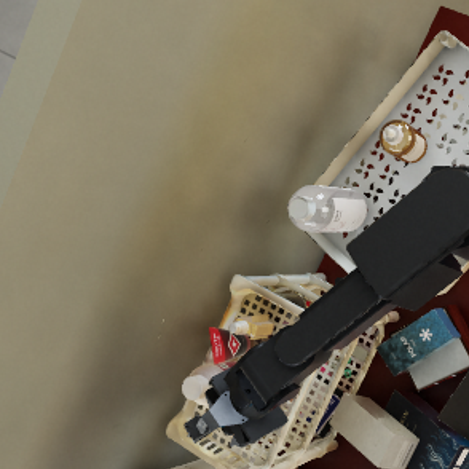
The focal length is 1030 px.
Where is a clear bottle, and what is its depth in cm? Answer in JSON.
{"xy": [338, 209], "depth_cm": 141.4}
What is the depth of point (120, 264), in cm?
128.3
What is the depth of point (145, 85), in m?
1.15
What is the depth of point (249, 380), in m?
1.31
